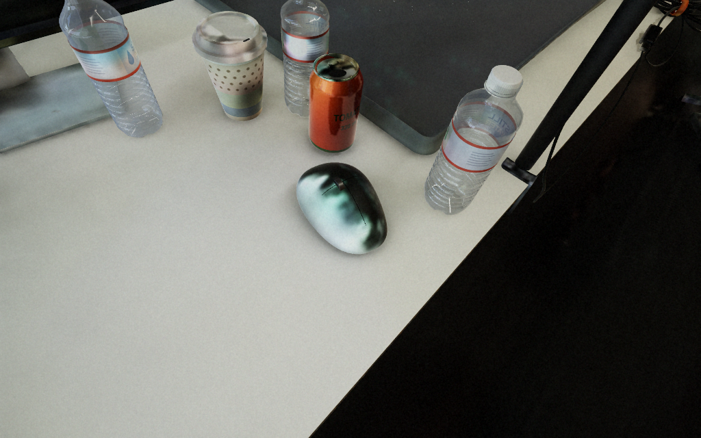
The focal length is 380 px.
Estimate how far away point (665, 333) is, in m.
1.235
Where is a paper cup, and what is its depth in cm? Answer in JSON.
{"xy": [240, 91], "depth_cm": 51.4}
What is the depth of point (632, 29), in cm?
37.1
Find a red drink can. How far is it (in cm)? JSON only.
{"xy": [326, 90], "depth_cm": 45.1}
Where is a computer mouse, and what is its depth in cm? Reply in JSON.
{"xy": [330, 211], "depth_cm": 43.2}
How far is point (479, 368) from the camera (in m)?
1.123
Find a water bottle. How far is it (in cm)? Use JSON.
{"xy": [119, 85], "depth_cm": 45.5}
